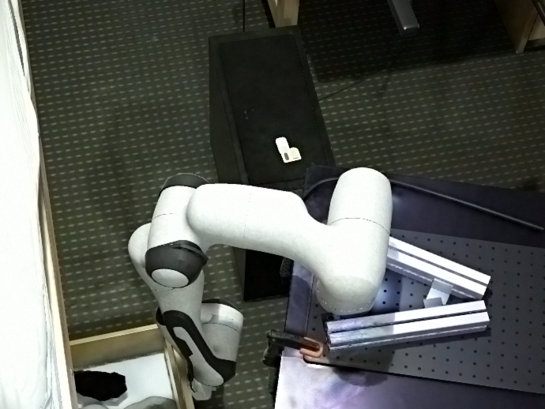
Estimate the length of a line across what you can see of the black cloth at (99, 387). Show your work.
True span ≈ 7.4 cm
Opposite edges: (99, 401), (100, 371)
Apparent span = sqrt((100 - 99)^2 + (401 - 371)^2) = 30 px
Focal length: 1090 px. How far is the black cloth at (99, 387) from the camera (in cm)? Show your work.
Depth = focal length * true span / apparent span = 1090 * 7.4 / 30 = 268.9 cm
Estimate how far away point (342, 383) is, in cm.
201.7
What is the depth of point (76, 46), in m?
3.313
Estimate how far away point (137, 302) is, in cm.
291.3
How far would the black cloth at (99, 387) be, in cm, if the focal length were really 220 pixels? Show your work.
Depth = focal length * true span / apparent span = 220 * 7.4 / 30 = 54.3 cm
